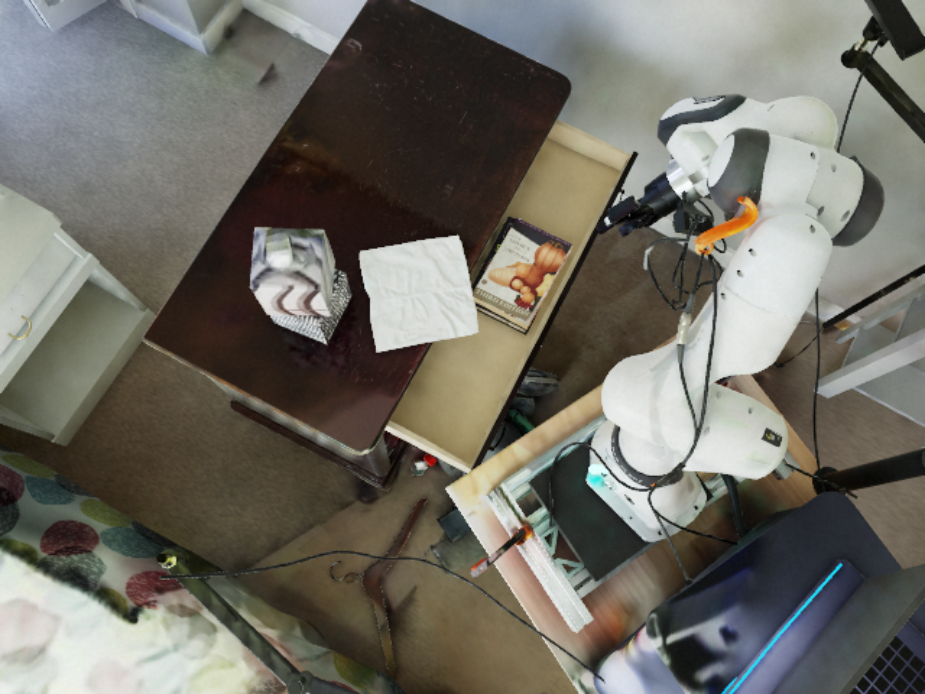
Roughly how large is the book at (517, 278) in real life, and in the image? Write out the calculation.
Physical size ≈ 20.4 cm
Endpoints: (498, 313), (544, 231)
Apparent size = √((544 - 498)² + (313 - 231)²) = 94 px
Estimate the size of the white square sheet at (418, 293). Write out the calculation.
Physical size ≈ 20.6 cm
Endpoints: (409, 242), (428, 342)
Apparent size = √((428 - 409)² + (342 - 242)²) = 102 px
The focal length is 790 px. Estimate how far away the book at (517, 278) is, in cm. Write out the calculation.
Depth = focal length × physical size / apparent size = 790 × 20.4 / 94 = 171.4 cm
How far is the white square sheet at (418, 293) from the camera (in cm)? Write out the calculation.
Depth = focal length × physical size / apparent size = 790 × 20.6 / 102 = 159.5 cm
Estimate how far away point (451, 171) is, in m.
1.624
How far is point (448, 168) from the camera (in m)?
1.626
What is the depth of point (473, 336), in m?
1.656
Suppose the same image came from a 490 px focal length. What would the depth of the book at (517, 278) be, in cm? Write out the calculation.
Depth = focal length × physical size / apparent size = 490 × 20.4 / 94 = 106.3 cm
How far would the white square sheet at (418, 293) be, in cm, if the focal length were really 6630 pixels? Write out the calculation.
Depth = focal length × physical size / apparent size = 6630 × 20.6 / 102 = 1339.0 cm
